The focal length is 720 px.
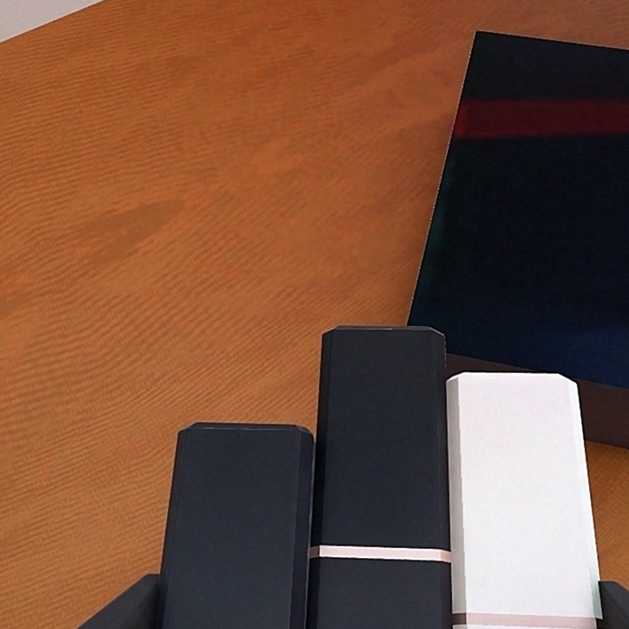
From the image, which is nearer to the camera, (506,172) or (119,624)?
(119,624)

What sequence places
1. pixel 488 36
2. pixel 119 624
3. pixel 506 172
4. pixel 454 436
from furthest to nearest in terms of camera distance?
1. pixel 488 36
2. pixel 506 172
3. pixel 454 436
4. pixel 119 624

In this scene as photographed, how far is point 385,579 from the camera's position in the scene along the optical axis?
98 millimetres

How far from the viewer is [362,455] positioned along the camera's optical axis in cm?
10.7

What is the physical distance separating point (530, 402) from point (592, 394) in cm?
7.9

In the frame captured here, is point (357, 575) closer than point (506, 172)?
Yes

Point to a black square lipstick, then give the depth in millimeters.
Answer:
[238, 577], 97 millimeters

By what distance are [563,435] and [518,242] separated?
0.099m

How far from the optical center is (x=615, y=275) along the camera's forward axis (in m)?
0.189

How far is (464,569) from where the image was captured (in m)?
0.098

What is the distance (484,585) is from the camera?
9.7cm

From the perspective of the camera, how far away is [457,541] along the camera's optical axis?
0.101m

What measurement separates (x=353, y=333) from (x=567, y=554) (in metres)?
0.046

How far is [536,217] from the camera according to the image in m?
0.200

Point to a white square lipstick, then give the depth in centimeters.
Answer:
[525, 487], 10.3 centimeters

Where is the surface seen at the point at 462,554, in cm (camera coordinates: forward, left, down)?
(9.9, -2.1, 3.4)

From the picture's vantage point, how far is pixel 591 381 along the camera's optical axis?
0.571ft

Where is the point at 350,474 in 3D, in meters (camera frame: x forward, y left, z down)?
(0.106, -0.005, 0.024)

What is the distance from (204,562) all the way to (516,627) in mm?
43
